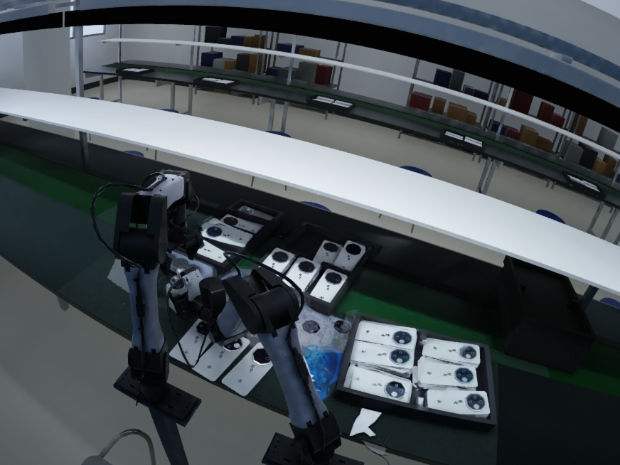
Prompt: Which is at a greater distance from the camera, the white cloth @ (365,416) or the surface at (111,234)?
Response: The surface at (111,234).

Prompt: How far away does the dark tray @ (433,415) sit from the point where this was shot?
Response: 81.5 centimetres.

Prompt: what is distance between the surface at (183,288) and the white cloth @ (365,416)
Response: 59.2 centimetres.

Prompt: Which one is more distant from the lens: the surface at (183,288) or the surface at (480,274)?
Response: The surface at (480,274).

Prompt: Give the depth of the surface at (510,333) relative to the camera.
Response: 107.2 centimetres.

